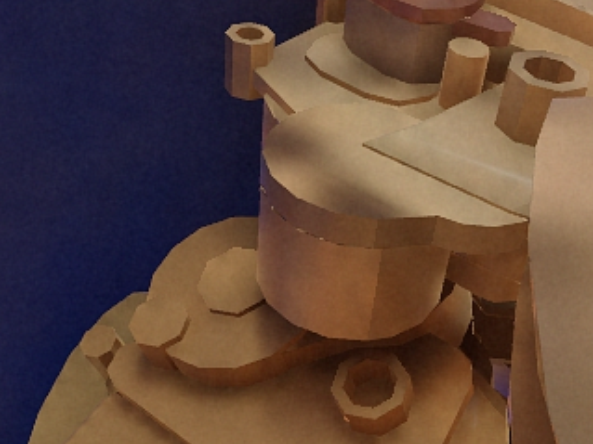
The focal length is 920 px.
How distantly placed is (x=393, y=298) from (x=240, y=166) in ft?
0.326

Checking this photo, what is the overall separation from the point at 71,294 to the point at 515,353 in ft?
0.470

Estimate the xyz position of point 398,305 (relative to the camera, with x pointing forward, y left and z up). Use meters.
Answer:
(0.120, -0.013, -0.011)

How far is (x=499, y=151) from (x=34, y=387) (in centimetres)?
14.6

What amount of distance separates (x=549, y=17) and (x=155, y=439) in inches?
3.57

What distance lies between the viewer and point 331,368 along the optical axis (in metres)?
0.137

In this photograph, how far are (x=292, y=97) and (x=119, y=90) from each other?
57 mm

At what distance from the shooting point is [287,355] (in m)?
0.136

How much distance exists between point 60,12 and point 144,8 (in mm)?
15

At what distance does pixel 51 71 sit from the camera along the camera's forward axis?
0.172m

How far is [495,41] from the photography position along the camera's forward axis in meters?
0.135

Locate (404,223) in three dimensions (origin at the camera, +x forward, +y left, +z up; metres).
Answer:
(0.112, -0.013, 0.000)

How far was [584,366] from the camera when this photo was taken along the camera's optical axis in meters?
0.057

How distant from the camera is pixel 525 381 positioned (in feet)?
0.276

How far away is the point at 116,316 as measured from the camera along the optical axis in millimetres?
188

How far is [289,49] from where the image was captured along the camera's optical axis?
0.149 m

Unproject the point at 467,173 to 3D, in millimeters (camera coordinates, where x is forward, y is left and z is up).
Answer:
(116, -22, 6)

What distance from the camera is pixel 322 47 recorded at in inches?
5.83
